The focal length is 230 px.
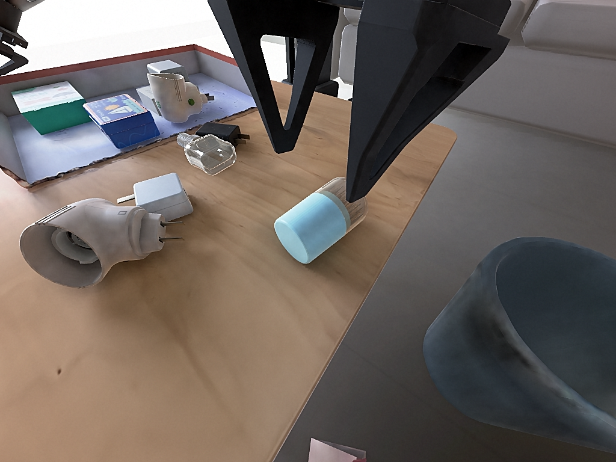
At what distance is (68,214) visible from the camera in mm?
142

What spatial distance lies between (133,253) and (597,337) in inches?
24.14

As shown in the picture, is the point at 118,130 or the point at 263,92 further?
the point at 118,130

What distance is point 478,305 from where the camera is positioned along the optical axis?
29.2cm

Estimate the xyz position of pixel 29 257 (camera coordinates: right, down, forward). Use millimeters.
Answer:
(-170, 16, 138)

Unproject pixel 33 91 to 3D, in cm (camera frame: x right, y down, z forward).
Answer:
(-39.1, -19.9, 32.4)

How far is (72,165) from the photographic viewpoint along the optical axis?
0.259 meters

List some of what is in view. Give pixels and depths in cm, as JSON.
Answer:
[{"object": "clear container", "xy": [294, 233], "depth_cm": 15.2}, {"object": "small white usb charger", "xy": [171, 197], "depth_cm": 19.3}, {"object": "white round plug", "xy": [175, 107], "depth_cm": 30.2}, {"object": "blue box", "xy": [123, 121], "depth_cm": 26.7}, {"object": "clear bottle", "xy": [212, 155], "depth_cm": 23.5}]

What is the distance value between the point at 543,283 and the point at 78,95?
0.770m

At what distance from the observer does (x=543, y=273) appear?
14.60 inches

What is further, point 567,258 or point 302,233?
point 567,258

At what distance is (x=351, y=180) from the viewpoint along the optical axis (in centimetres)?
10.4

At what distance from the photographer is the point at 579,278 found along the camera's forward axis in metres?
0.347

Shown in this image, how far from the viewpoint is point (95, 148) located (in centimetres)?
28.2

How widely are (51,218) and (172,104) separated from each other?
23.1 centimetres

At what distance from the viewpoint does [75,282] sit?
157mm

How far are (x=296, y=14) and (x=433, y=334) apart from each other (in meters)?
0.515

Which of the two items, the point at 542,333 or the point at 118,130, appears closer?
the point at 118,130
